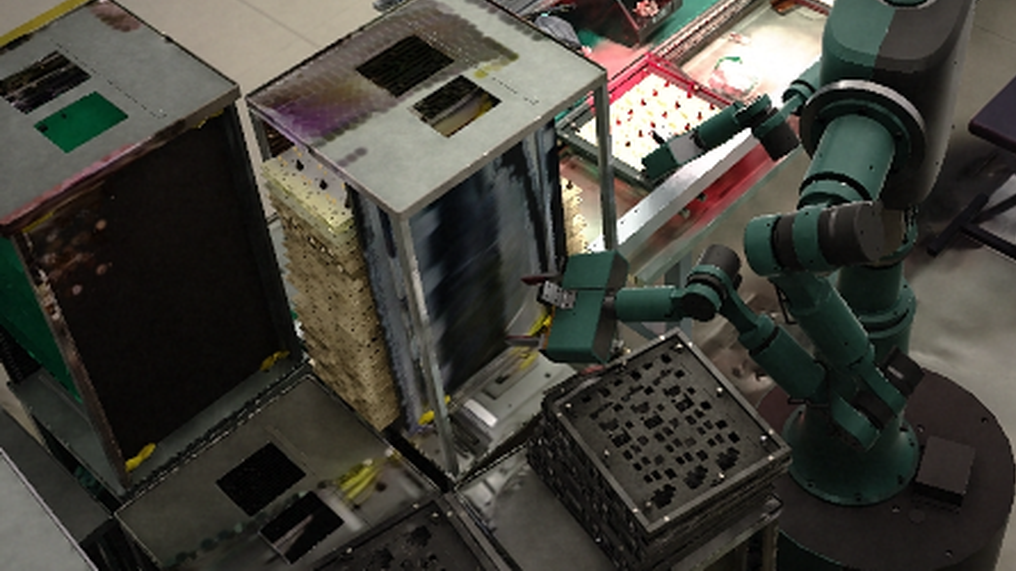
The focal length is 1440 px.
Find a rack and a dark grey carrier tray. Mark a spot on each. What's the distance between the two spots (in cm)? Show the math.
Rack: at (122, 218), depth ≈ 188.8 cm
Dark grey carrier tray: at (768, 446), depth ≈ 195.8 cm
Difference across the image ≈ 91.1 cm
Depth difference = 195.8 - 188.8 = 7.0 cm
Straight-line distance = √(difference across the image² + depth difference²) = √(91.1² + 7.0²) = 91.4 cm
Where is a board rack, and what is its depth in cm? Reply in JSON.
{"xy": [469, 204], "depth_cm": 197.9}
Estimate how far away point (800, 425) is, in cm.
261.5
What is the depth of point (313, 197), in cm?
186.2
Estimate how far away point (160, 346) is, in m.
2.05
